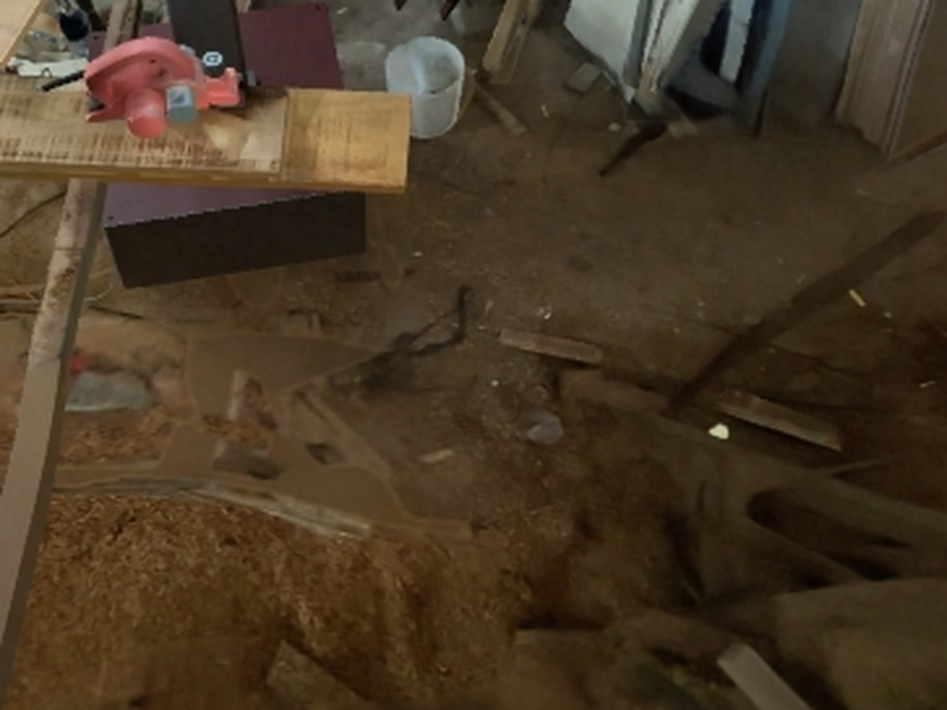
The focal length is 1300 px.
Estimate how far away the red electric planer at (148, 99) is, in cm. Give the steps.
True size ≈ 15.6 cm
Edge pixels: (129, 41), (160, 132)
Size in pixels = sqrt((160 - 129)^2 + (132 - 41)^2) = 96 px
Depth = focal length * true size / size in pixels = 1300 * 15.6 / 96 = 211.2 cm
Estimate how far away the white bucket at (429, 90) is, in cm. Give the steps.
True size ≈ 25.6 cm
Edge pixels: (423, 36), (423, 138)
Size in pixels = 138 - 36 = 102 px
Depth = focal length * true size / size in pixels = 1300 * 25.6 / 102 = 326.3 cm
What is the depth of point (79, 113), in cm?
225.5
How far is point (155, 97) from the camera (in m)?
2.19
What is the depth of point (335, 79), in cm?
302.2
